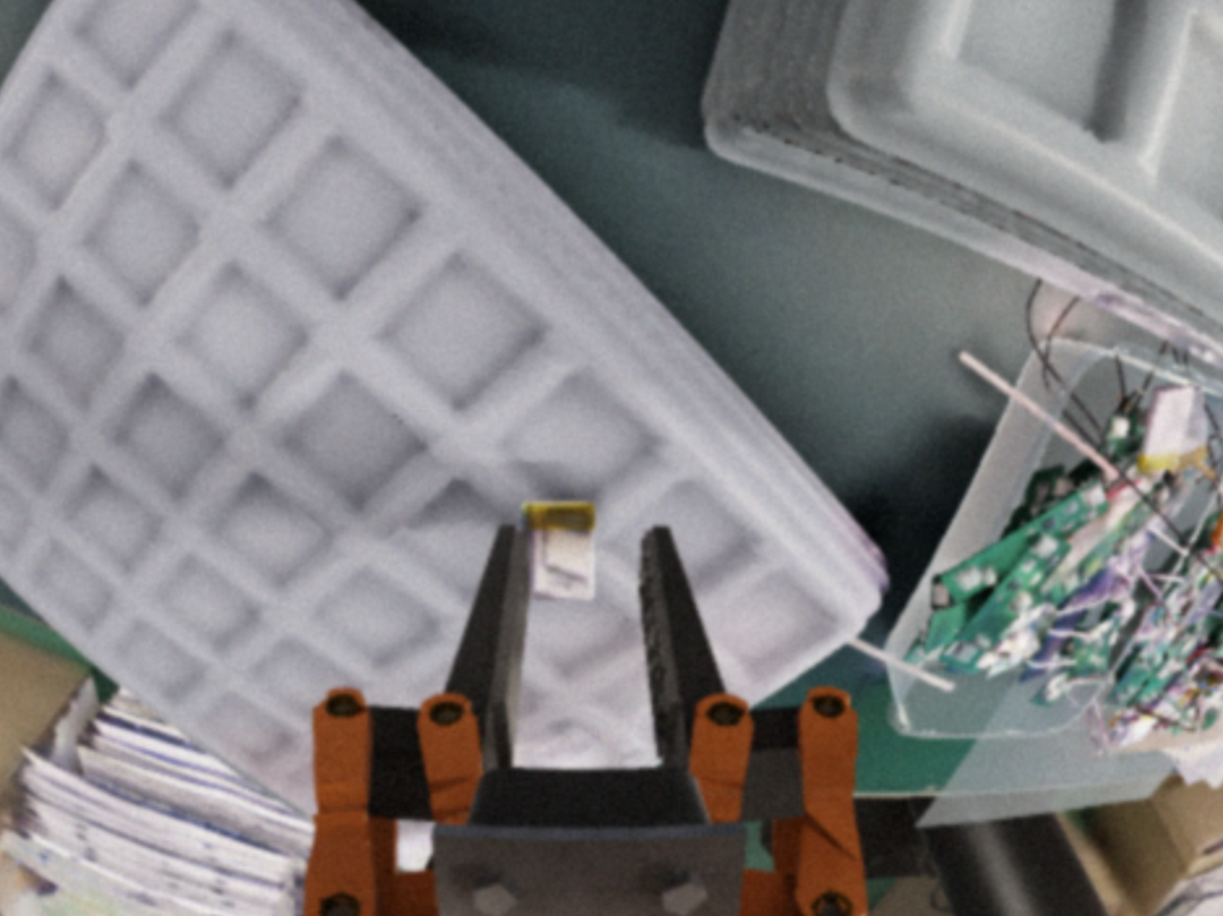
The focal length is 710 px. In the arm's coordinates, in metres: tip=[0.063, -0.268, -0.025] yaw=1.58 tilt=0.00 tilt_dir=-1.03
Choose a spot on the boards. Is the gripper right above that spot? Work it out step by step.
Boards: at (1117, 499)
Going straight down, the gripper lands at: (583, 526)
Error right in the image ~ 0.199 m
Error up in the image ~ -0.004 m
Image right, in the arm's axes = (cos(yaw), sin(yaw)) = (cos(1.58), sin(1.58)) = (-0.009, 1.000)
Image up, in the arm's axes = (-sin(yaw), cos(yaw)) = (-1.000, -0.009)
Move = error right * image right + error up * image up = 0.199 * (-0.009, 1.000) + (-0.004) * (-1.000, -0.009) = (0.002, 0.199) m
New position = tip + move = (0.063, -0.268) + (0.002, 0.199) = (0.065, -0.069) m
Distance to move = sqrt(0.002**2 + 0.199**2) = 0.199 m
Lined up (within 0.02 m)? 0.199 >= 0.02, so no
